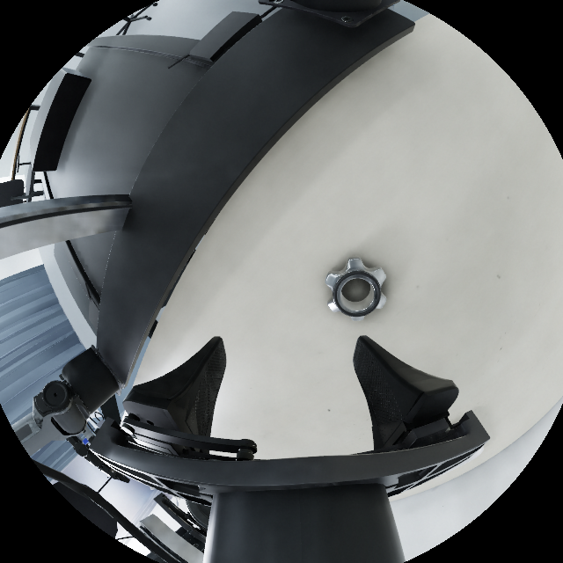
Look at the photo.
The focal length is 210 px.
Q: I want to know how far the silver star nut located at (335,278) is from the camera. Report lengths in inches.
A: 6 in
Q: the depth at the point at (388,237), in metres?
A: 0.15 m
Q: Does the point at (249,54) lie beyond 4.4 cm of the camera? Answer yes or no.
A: yes
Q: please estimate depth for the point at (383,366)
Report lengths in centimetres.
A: 9 cm
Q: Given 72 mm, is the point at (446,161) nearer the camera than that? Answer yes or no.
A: no
